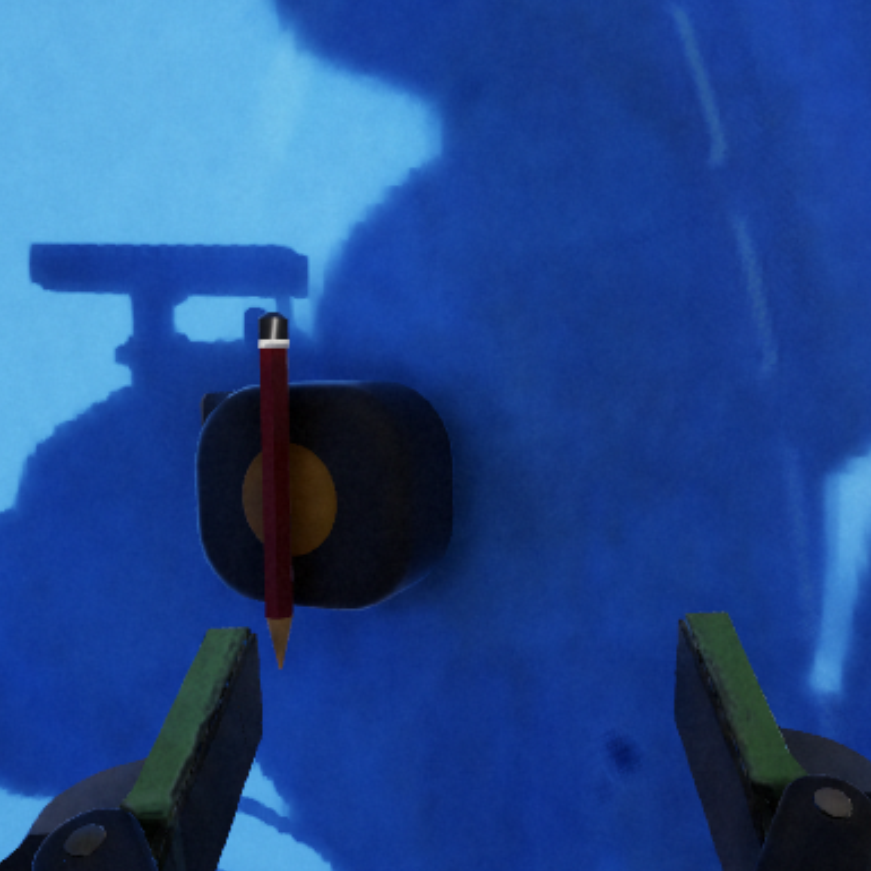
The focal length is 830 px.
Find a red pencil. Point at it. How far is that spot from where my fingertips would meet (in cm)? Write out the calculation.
Where the fingertips would meet: pixel (469, 643), depth ~ 15.5 cm
Red pencil: pixel (270, 331), depth ~ 21.0 cm
Forward = object depth - fingertip depth = 21.0 - 15.5 = 5.5 cm
Right of the fingertips ~ -5.3 cm
Down from the fingertips ~ -6.1 cm
Straight-line distance = sqrt(forward**2 + right**2 + down**2) = sqrt(5.5**2 + (-5.3)**2 + (-6.1)**2) = 9.8 cm
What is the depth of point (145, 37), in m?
0.256
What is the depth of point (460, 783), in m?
0.236
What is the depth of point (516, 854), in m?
0.228
